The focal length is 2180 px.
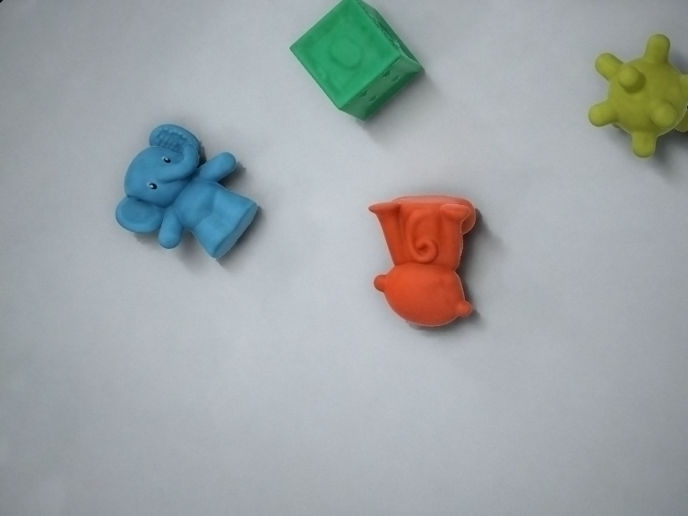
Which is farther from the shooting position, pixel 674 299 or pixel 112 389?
pixel 112 389

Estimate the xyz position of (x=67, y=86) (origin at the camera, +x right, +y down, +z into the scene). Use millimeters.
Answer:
(-190, -118, 1501)

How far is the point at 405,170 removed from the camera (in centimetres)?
142.2

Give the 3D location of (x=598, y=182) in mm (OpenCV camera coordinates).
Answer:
(162, -48, 1382)

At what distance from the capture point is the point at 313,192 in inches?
56.69

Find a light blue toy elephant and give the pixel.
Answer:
(155,179)

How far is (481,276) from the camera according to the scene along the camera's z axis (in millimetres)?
1400

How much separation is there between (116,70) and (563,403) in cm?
38.5

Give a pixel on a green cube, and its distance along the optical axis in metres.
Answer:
[356,50], 1.382 metres

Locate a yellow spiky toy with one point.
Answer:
(640,94)

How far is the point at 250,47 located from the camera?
1462 millimetres

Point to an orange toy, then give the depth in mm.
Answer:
(432,255), 1372 mm

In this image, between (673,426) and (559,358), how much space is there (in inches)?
3.29

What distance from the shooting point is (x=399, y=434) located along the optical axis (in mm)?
1408

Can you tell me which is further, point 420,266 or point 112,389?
point 112,389

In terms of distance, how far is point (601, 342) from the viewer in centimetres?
137.3

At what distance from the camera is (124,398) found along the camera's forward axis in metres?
1.469

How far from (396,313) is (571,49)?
204mm

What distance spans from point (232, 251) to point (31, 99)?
185 mm

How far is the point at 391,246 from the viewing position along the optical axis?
1.383m
